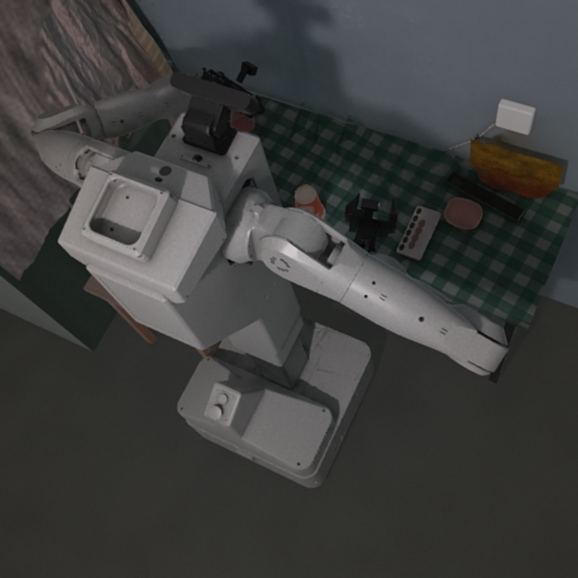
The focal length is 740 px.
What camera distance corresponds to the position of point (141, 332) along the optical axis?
277.3 cm

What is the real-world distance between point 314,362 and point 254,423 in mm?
377

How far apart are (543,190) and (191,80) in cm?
108.4

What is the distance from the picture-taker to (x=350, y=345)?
2.516m

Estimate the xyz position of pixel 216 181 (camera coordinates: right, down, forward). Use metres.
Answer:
(-0.139, -0.206, 1.427)

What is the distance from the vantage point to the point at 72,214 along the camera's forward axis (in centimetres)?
136.4

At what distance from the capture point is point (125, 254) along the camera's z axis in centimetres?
130.4

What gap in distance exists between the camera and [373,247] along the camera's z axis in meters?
1.867

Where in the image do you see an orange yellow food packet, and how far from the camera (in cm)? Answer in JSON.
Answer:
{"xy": [515, 168], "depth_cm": 201.1}

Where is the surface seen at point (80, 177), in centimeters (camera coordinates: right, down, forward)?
(-46.8, -25.1, 167.2)

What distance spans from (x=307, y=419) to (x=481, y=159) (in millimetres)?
925

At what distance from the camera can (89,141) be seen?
1.663 meters

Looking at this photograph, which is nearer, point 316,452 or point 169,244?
point 169,244

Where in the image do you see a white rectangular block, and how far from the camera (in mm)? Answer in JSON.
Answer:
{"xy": [422, 221], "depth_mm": 2091}

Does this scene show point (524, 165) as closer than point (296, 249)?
No

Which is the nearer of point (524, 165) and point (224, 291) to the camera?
point (224, 291)

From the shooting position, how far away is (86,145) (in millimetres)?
1646

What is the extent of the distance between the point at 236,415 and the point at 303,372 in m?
0.462

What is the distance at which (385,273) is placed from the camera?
1.435m
